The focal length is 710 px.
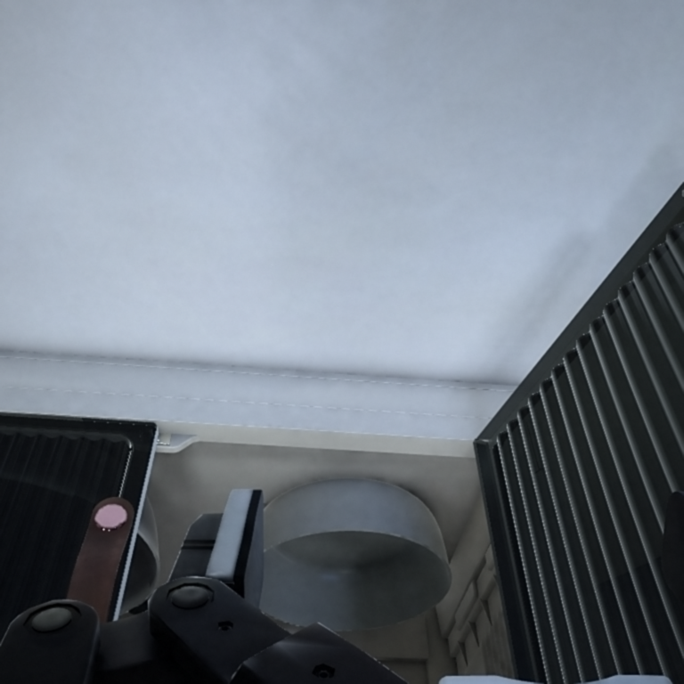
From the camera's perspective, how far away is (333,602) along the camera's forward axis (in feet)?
1.90

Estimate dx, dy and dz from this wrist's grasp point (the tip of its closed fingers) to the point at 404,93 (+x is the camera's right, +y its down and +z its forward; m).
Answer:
(0.002, -0.151, 0.155)

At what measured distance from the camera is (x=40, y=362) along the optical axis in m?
0.43

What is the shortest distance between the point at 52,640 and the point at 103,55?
0.28 m

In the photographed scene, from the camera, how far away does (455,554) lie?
0.58 metres

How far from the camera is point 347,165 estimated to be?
34.7cm

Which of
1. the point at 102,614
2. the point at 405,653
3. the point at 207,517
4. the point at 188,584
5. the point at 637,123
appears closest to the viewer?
the point at 188,584

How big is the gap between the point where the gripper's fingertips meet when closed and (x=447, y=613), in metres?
0.48

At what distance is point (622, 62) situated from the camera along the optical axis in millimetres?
314

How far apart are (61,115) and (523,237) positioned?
9.29 inches

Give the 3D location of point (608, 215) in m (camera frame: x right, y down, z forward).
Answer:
(0.139, -0.065, 0.370)

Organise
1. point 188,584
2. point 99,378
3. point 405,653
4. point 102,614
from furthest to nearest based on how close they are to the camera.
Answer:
point 405,653, point 99,378, point 102,614, point 188,584

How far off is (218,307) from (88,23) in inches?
6.41

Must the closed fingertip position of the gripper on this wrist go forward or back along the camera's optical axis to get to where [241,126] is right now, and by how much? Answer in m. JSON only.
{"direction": "forward", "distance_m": 0.165}

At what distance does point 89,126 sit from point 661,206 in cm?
28.5

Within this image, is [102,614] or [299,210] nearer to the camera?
[102,614]

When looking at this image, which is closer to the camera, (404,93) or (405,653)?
(404,93)

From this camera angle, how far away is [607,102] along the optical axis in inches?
12.88

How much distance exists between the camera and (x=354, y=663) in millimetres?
86

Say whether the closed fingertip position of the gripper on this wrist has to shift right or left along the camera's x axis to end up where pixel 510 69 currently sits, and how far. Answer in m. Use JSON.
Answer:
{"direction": "right", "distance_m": 0.049}

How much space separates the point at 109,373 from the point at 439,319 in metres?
0.20

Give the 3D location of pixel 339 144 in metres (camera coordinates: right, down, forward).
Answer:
(-0.001, -0.094, 0.339)

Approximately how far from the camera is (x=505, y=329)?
1.396 feet

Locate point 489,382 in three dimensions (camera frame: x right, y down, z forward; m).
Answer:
(0.095, 0.026, 0.458)

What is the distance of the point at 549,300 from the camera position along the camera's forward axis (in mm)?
410

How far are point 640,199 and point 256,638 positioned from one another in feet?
1.09

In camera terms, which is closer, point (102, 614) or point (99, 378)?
point (102, 614)
